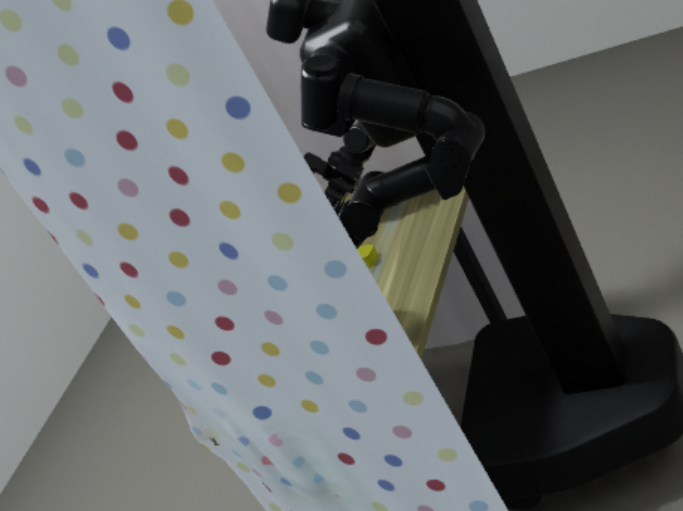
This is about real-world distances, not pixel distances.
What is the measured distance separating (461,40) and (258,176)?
0.67 m

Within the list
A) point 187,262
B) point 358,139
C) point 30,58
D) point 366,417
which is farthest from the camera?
point 358,139

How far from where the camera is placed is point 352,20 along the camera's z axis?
79.40 inches

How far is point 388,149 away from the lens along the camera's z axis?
2906mm

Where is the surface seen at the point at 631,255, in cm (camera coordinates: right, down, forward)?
(98.9, 0.1, 336.1)

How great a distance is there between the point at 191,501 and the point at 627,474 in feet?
5.01

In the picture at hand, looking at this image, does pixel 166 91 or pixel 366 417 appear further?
pixel 366 417

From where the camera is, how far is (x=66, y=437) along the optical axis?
4104 millimetres

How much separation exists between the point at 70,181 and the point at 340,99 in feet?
1.83

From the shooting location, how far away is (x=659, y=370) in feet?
8.31

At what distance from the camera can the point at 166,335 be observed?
1.94 m

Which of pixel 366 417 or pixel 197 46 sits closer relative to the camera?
pixel 197 46

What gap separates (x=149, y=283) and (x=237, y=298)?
0.18 meters

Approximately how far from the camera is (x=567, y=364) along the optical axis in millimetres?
2540

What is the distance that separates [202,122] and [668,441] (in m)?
1.59

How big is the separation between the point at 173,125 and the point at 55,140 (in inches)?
9.94

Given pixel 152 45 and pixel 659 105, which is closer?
pixel 152 45

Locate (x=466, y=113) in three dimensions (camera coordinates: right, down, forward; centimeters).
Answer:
(24.2, -27.7, 191.2)

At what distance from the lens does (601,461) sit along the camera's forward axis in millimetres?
2499

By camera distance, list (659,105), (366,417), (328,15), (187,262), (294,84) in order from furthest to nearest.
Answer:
(659,105) > (294,84) > (328,15) > (366,417) > (187,262)

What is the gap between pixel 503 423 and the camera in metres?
2.63

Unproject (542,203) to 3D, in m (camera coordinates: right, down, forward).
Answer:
(0.457, -0.119, 2.238)

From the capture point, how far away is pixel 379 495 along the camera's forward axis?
6.834 ft
